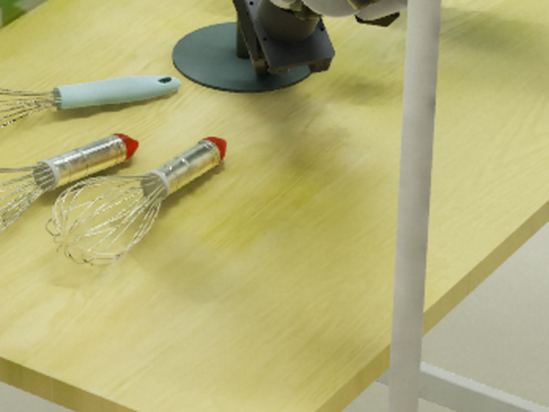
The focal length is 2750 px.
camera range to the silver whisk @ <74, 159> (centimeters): 244
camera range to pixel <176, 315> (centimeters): 228
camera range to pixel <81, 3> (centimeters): 277
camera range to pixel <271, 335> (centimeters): 226
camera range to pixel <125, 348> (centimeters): 224
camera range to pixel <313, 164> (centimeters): 250
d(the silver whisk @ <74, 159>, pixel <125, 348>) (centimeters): 26
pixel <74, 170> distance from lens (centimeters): 243
